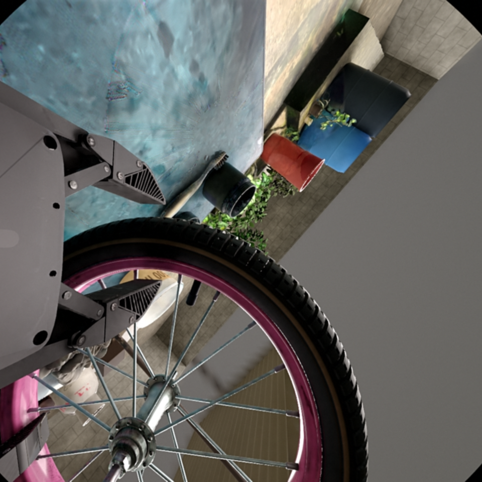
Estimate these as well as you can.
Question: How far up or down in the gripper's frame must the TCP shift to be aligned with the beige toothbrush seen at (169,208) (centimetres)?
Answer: up by 5.9 cm

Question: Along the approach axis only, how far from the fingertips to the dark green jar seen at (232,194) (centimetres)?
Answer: 16.5 cm

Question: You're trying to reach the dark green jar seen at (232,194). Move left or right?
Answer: right

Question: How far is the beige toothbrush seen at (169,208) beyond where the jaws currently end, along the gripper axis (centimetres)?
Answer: 12.4 cm

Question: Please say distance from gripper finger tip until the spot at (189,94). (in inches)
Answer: 6.8 in

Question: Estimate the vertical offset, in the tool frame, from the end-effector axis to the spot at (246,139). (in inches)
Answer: up by 8.3 in

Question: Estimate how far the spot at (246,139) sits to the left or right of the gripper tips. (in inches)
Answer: right by 3.4 in

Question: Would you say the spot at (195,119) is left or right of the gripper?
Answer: right

